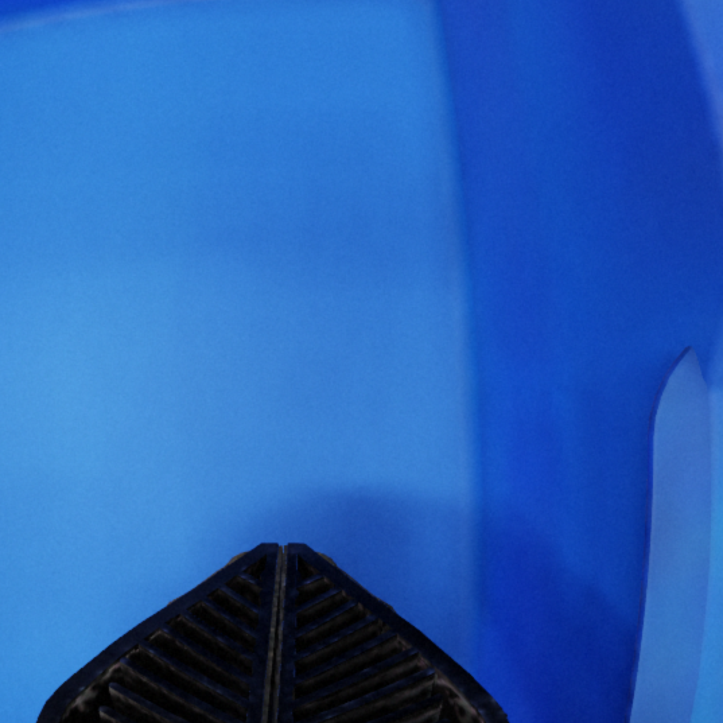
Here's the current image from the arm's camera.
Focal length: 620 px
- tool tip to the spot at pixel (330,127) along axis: 6.2 centimetres
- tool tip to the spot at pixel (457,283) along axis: 4.9 centimetres
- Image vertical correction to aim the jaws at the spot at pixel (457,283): Up
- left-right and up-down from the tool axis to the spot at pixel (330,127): 0.8 centimetres right, then 7.7 centimetres up
